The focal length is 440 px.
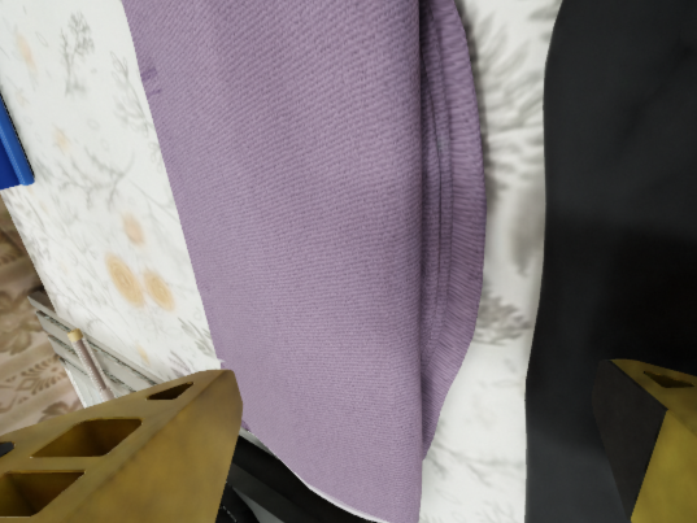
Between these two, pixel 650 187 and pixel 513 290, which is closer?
pixel 650 187

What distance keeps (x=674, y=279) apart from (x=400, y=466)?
0.13 metres

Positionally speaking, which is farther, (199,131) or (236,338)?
(236,338)

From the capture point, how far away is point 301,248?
14.8 cm

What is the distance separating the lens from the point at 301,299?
0.529ft

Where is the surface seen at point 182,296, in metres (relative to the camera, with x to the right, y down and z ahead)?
(-0.090, 0.018, 0.261)

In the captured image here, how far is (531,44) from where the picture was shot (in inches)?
3.57

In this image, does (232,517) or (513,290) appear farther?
(232,517)

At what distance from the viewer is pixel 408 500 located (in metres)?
0.18

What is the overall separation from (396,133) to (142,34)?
11.1 cm

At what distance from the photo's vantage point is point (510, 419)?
0.482 ft

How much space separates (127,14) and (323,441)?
0.18 m

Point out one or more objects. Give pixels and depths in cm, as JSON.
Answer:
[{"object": "slender rod", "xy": [101, 379], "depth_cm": 41.5}, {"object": "purple folded cloth", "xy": [256, 3], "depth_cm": 11.4}]

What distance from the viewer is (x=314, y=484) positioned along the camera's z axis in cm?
22.4

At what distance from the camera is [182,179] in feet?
0.61

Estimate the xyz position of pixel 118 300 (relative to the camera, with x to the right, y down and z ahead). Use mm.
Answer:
(-153, 24, 325)

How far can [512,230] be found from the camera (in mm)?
115

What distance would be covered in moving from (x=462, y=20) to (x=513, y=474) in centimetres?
15.0
